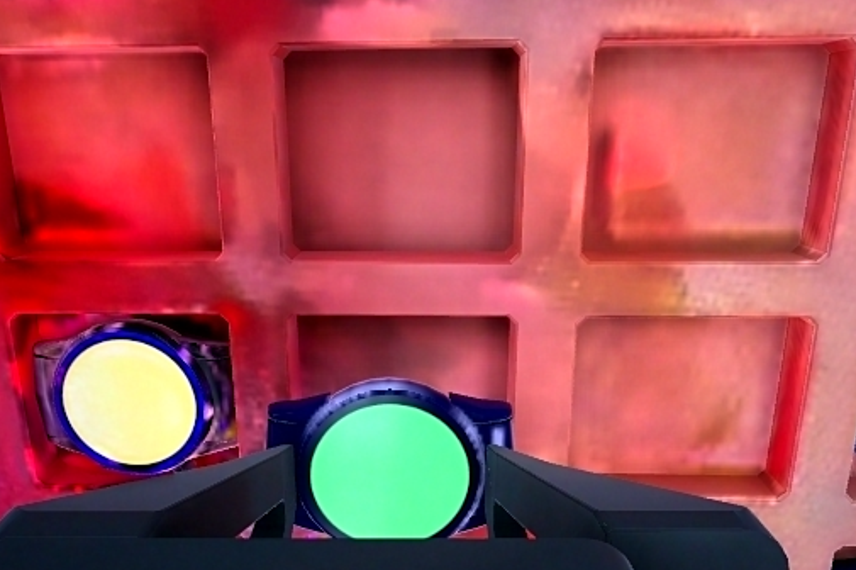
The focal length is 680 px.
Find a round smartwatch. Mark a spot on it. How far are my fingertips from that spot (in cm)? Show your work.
Where the fingertips would meet: pixel (390, 472), depth: about 15.1 cm
Round smartwatch: pixel (129, 379), depth: about 17.1 cm
Forward = object depth - fingertip depth = 17.1 - 15.1 = 2.0 cm
Right of the fingertips: about -6.6 cm
Down from the fingertips: about -1.9 cm
Total distance = sqrt(forward^2 + right^2 + down^2) = sqrt(2.0^2 + (-6.6)^2 + (-1.9)^2) = 7.2 cm
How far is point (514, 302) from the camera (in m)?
0.160
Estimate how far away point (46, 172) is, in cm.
16.9
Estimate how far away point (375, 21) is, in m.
0.144
